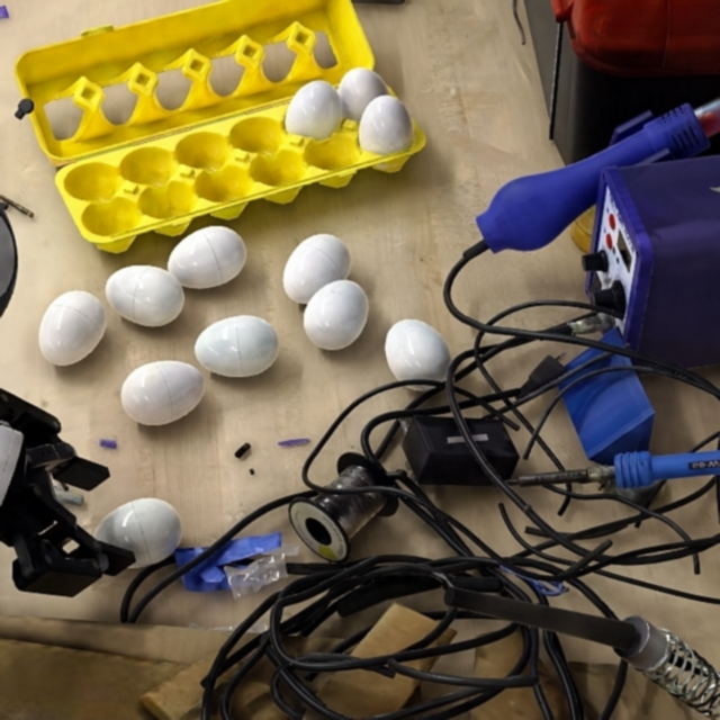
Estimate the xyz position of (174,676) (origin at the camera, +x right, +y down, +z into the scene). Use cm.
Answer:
(-11.8, 20.1, 126.3)

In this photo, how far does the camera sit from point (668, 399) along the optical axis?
4.844 ft

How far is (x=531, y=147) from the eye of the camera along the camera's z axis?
1664 millimetres

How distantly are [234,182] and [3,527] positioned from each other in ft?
1.51

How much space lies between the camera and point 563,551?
1.38m

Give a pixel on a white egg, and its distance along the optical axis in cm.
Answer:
(339,317), 147.4 cm

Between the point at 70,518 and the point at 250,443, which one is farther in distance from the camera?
the point at 250,443

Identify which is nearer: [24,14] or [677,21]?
[677,21]

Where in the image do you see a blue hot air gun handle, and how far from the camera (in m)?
(527, 200), 1.494 m

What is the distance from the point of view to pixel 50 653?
128.2cm

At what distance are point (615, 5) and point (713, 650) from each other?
1.571 ft

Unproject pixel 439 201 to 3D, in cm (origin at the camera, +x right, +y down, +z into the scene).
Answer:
(6.5, -12.9, 161.8)

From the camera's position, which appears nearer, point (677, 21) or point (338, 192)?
point (677, 21)

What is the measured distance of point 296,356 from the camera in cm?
150.2

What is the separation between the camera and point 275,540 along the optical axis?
1357 millimetres

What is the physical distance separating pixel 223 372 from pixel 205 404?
2.7cm

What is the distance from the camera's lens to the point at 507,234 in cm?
150.1

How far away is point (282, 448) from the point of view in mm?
1441

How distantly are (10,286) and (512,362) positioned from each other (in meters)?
0.51
